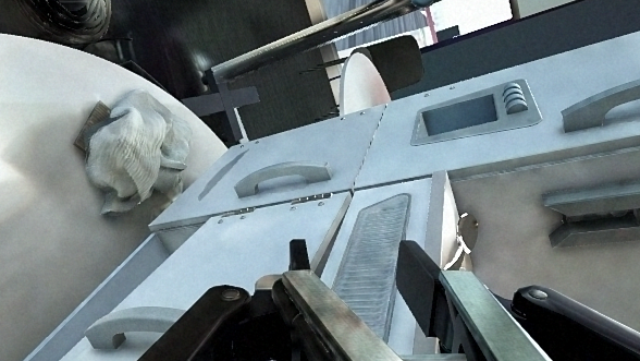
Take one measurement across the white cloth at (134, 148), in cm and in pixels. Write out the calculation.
Real size ≈ 14.4 cm
Edges: (113, 105), (155, 190)
Apparent size = √((155 - 113)² + (190 - 105)²) = 95 px
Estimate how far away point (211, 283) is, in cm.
33.6
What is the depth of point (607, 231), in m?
0.321
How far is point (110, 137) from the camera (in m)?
0.540
